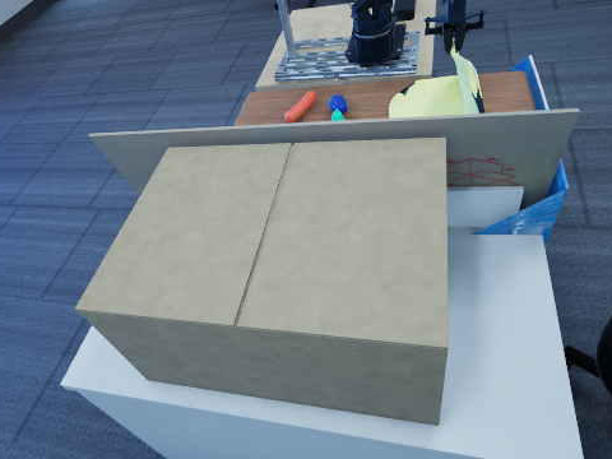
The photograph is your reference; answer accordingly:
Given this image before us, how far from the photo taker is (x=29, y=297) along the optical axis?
5.666ft

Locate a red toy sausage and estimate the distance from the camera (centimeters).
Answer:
(301,106), 106.1 centimeters

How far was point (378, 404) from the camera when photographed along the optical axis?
66.3 cm

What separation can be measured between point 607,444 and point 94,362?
1.16 metres

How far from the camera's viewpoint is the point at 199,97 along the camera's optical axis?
2534mm

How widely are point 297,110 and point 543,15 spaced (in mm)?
2018

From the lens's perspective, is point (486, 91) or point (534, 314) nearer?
point (534, 314)

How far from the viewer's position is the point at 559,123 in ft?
2.29

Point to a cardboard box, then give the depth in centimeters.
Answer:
(273, 269), 60.9 centimeters

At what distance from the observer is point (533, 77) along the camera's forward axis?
996mm

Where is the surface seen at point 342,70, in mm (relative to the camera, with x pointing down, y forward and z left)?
(-424, 1214, -95)

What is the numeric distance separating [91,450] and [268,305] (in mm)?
1071

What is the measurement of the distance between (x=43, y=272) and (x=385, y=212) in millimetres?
1692

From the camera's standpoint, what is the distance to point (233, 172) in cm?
76.3

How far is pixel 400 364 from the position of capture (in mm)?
550

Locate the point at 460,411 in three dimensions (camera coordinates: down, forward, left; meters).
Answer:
(0.269, 0.690, -0.228)

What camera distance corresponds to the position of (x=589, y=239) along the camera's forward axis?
1.49m

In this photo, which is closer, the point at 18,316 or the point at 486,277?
the point at 486,277

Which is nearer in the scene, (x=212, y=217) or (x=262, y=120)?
(x=212, y=217)
